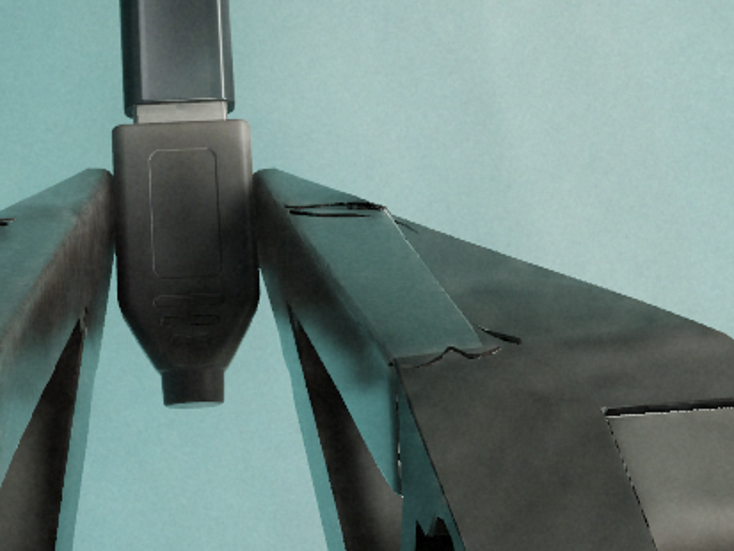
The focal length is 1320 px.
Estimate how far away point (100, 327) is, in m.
0.157
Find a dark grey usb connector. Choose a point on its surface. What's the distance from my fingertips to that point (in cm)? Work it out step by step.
Where the fingertips would meet: at (183, 208), depth ~ 16.4 cm
Dark grey usb connector: at (196, 311), depth ~ 15.9 cm
Forward = object depth - fingertip depth = 15.9 - 16.4 = -0.5 cm
Right of the fingertips ~ 0.2 cm
Down from the fingertips ~ 1.3 cm
Distance = sqrt(forward**2 + right**2 + down**2) = sqrt((-0.5)**2 + 0.2**2 + 1.3**2) = 1.4 cm
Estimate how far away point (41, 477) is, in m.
0.134
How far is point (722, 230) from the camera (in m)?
0.280
